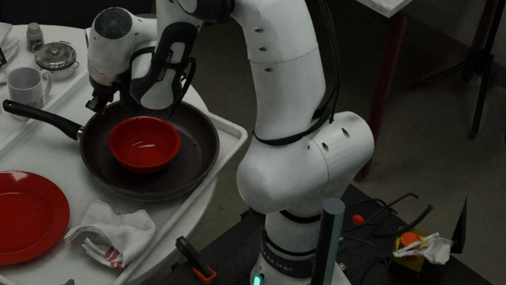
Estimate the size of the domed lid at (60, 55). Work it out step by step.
Physical span ≈ 9.6 cm
Endpoints: (35, 55), (75, 55)
Apparent span = 75 - 35 = 40 px
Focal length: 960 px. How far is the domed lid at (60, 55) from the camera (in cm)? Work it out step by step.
Depth = focal length * physical span / apparent span = 960 * 9.6 / 40 = 230.4 cm
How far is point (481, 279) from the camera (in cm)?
190.0
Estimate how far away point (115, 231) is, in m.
1.968
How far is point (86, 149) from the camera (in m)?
2.149
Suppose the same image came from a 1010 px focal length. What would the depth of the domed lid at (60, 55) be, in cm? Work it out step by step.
Depth = focal length * physical span / apparent span = 1010 * 9.6 / 40 = 242.4 cm
